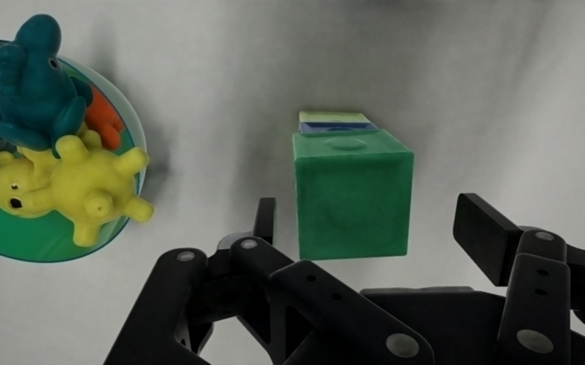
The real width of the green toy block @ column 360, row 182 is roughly 54 mm.
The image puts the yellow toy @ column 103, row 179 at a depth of 224 mm.
